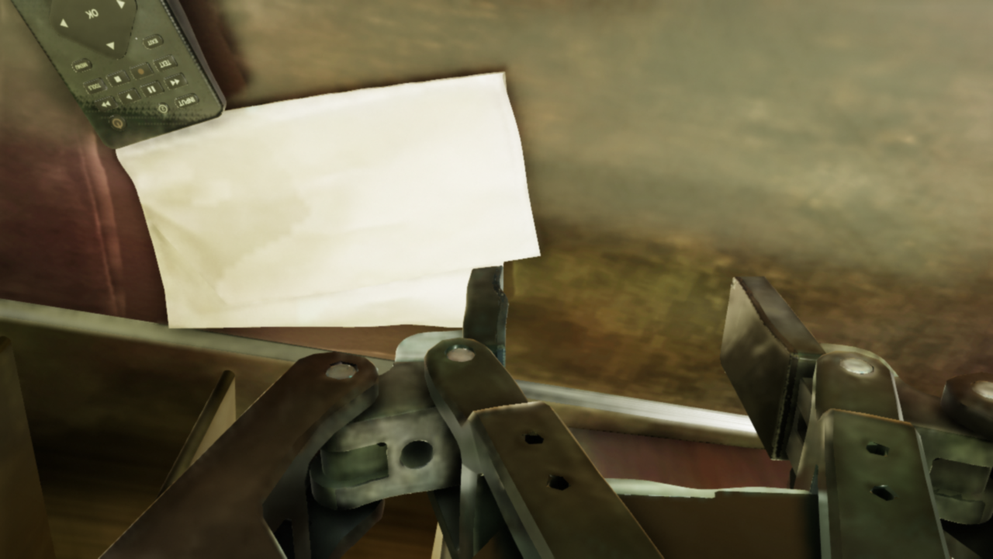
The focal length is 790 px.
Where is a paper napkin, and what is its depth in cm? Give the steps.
Pixel: (335, 199)
Edge pixels: (153, 248), (527, 189)
Size in the image = √((527 - 153)² + (248 - 189)²) = 379 px
Actual size ≈ 17.5 cm
Distance = focal length · actual size / size in the image = 790 · 17.5 / 379 = 36.5 cm
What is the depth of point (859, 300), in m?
0.369
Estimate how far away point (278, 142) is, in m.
0.332
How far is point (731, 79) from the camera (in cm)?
31.7
